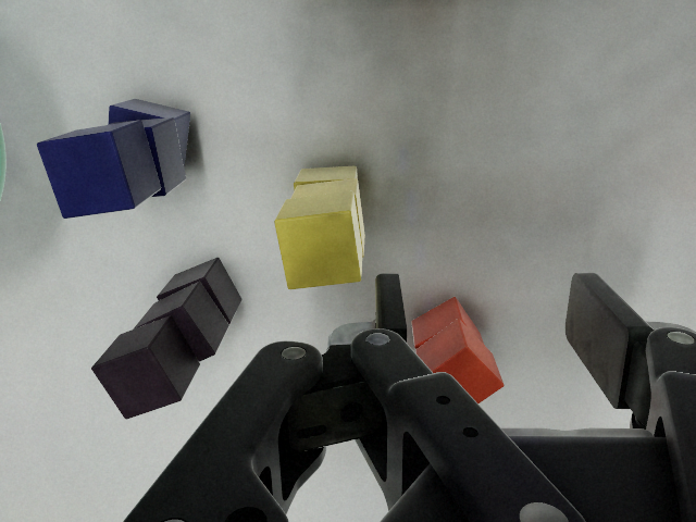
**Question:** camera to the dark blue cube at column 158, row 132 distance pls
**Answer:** 20.4 centimeters

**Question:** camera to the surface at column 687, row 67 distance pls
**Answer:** 23.0 centimeters

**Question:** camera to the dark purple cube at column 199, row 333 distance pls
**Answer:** 22.9 centimeters

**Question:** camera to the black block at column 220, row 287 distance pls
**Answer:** 25.9 centimeters

